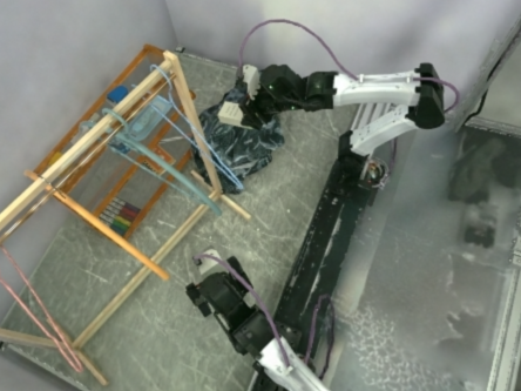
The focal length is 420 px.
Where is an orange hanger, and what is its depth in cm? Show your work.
Position in the image: (163, 275)
Edges: (25, 170), (170, 277)
Span in pixels = sqrt((170 - 25)**2 + (277 - 170)**2) = 180 px
Physical span ~ 36.2 cm
Depth = focal length * physical span / span in pixels = 420 * 36.2 / 180 = 84.5 cm
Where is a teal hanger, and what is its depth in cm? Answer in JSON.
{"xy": [120, 136], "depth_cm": 81.4}
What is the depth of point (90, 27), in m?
1.157
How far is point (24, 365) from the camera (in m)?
1.189
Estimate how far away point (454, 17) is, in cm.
106.6
